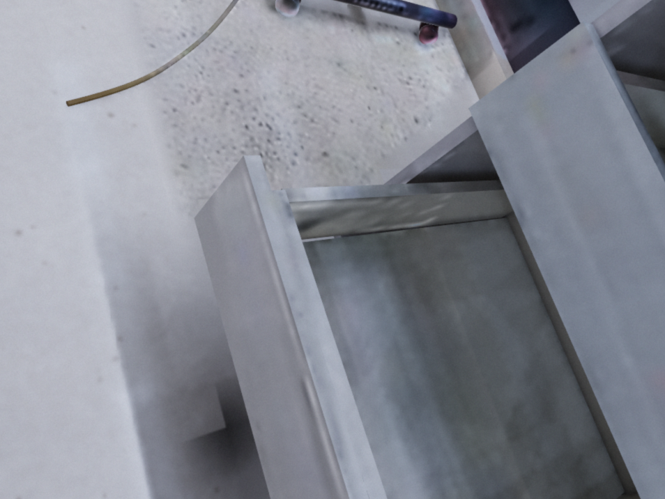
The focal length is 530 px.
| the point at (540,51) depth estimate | 129.3 cm |
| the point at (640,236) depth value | 47.3 cm |
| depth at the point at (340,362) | 49.4 cm |
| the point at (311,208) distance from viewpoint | 58.8 cm |
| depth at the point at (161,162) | 80.7 cm |
